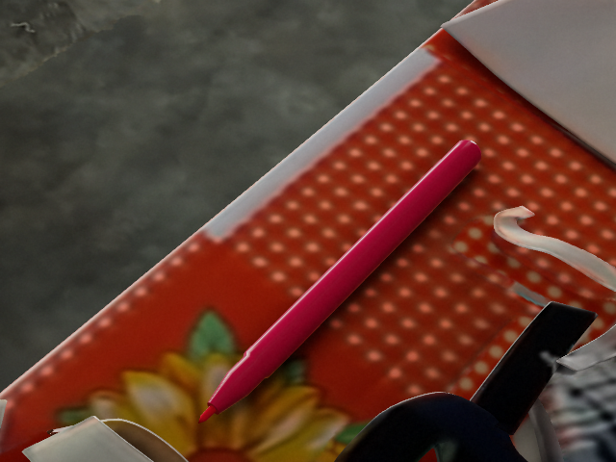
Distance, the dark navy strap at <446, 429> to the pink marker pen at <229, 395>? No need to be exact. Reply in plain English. The dark navy strap at <446, 429> and the pink marker pen at <229, 395> sit about 6 centimeters from each other.
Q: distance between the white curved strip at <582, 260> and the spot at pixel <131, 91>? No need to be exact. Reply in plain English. distance from the white curved strip at <582, 260> to the spot at pixel <131, 91> is roughly 117 centimeters
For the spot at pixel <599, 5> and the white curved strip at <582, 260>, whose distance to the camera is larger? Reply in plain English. Of the spot at pixel <599, 5> and the white curved strip at <582, 260>, the one farther from the camera is the spot at pixel <599, 5>.
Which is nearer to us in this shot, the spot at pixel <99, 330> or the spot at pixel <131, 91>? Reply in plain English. The spot at pixel <99, 330> and the spot at pixel <131, 91> differ in depth, and the closer of them is the spot at pixel <99, 330>.
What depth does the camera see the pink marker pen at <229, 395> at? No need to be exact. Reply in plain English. From the viewpoint of this photo, the pink marker pen at <229, 395> is 35 centimeters away.
